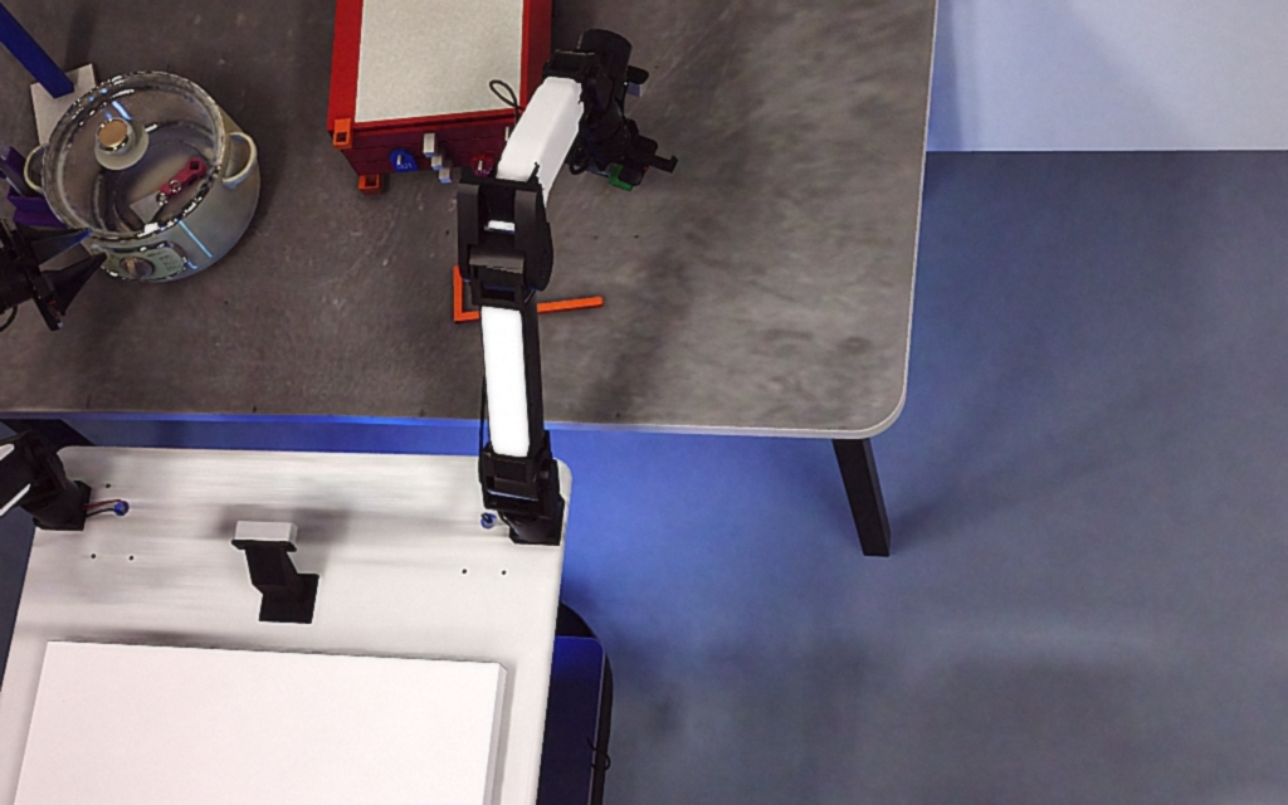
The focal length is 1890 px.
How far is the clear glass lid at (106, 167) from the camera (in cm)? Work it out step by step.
Physical size ≈ 23.6 cm
Edge pixels: (46, 198), (217, 113)
Size in the image = sqrt((217 - 46)^2 + (198 - 113)^2) = 191 px
Distance = focal length * physical size / size in the image = 1890 * 23.6 / 191 = 233.5 cm
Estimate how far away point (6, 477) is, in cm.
212.0
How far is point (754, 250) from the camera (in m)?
2.293
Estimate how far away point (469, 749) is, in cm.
209.7
